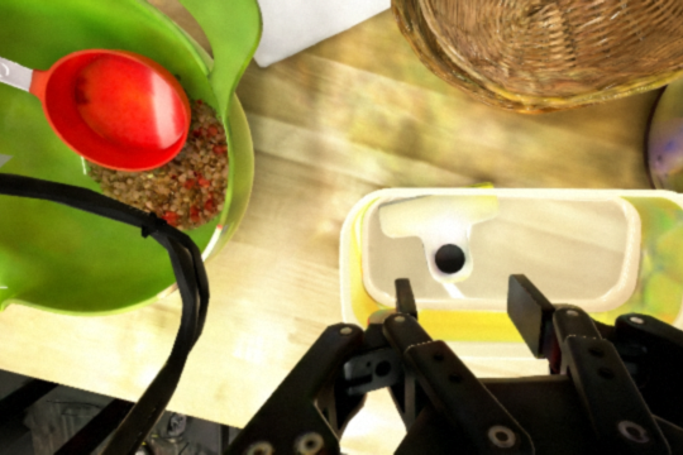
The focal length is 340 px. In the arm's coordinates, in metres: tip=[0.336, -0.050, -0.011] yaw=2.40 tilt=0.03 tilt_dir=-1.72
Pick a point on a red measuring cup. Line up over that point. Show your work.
Red measuring cup: at (90, 87)
Where the gripper would land: (437, 251)
Error right in the picture ≈ -0.229 m
Error up in the picture ≈ 0.115 m
Picture right, in the arm's axes = (cos(yaw), sin(yaw)) = (cos(2.40), sin(2.40)) = (-0.737, 0.675)
Picture up, in the arm's axes = (-sin(yaw), cos(yaw)) = (-0.675, -0.737)
Move = error right × picture right + error up × picture up = -0.229 × (-0.737, 0.675) + 0.115 × (-0.675, -0.737) = (0.091, -0.239) m
Target = tip + move = (0.336, -0.050) + (0.091, -0.239) = (0.427, -0.289) m
Distance to move = √(0.091² + (-0.239)²) = 0.256 m
Lined up before moving (within 0.02 m)? 0.256 ≥ 0.02, so no
